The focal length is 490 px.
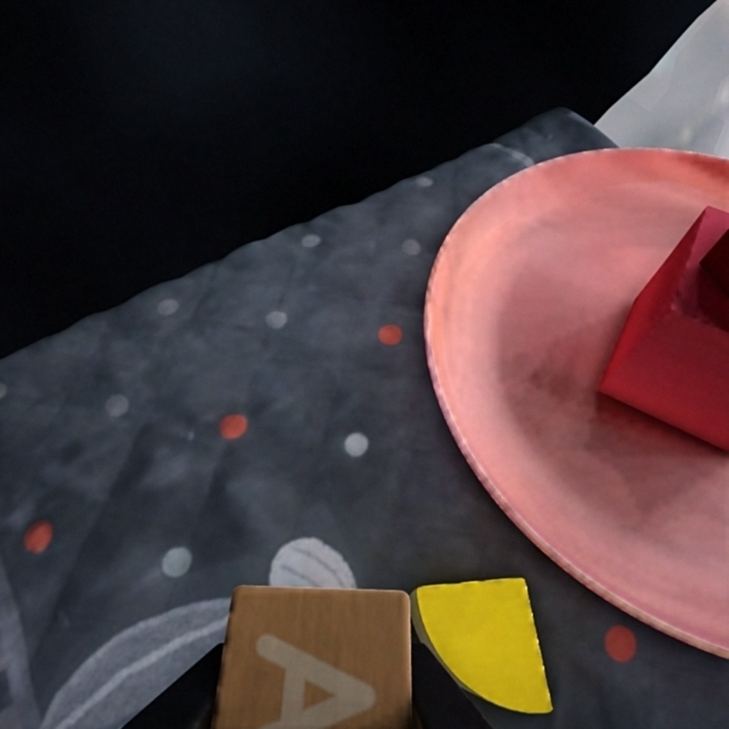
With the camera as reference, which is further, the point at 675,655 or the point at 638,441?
the point at 638,441

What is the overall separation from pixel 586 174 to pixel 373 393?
141 millimetres

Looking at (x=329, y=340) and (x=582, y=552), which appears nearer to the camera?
(x=582, y=552)

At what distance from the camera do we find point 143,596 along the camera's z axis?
150 mm

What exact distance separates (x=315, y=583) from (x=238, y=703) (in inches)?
3.15

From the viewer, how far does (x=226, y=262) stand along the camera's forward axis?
0.712 feet

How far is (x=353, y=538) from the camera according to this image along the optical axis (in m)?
0.156

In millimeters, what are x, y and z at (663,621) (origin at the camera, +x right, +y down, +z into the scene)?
(79, 68, 129)

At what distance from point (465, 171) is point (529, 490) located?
6.43 inches

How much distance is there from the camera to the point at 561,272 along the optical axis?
0.212 m

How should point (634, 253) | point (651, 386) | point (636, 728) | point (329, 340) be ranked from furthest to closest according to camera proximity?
point (634, 253) > point (329, 340) > point (651, 386) > point (636, 728)

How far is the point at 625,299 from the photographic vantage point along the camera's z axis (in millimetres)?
205

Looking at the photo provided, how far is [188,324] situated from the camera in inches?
7.91

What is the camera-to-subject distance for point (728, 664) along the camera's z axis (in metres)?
0.141

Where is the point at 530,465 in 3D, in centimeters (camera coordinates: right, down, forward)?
(5.7, 3.4, 16.8)

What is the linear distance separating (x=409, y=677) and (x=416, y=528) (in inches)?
3.40

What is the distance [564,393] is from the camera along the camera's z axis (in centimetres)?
18.3
